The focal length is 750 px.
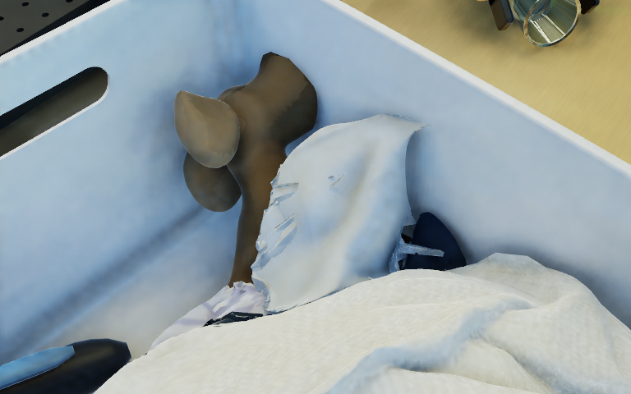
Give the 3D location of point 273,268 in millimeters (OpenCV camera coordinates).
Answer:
(-23, 39, 410)

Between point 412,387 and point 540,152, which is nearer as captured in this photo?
point 412,387

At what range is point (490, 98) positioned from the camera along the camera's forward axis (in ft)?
1.102

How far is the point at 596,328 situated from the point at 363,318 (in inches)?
3.70

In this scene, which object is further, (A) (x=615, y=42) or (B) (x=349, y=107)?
(A) (x=615, y=42)

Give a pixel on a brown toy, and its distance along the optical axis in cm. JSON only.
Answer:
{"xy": [227, 139], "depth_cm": 41.6}

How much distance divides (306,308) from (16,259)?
0.176 meters

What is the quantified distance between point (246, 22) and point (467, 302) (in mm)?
227

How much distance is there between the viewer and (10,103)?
37.0cm

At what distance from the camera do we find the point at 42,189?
0.409 metres

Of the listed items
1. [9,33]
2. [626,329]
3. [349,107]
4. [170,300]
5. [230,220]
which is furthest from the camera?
[9,33]

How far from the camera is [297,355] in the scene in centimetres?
30.1

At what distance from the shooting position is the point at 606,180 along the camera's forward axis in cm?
31.1

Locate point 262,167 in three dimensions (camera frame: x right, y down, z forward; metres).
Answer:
(-0.030, -0.016, 0.425)

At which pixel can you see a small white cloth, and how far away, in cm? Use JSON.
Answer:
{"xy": [322, 227], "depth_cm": 39.3}

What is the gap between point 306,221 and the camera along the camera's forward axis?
1.299ft

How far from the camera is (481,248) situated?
39.5cm

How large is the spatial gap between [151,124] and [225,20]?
0.247 ft

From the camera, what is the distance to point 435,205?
0.404m
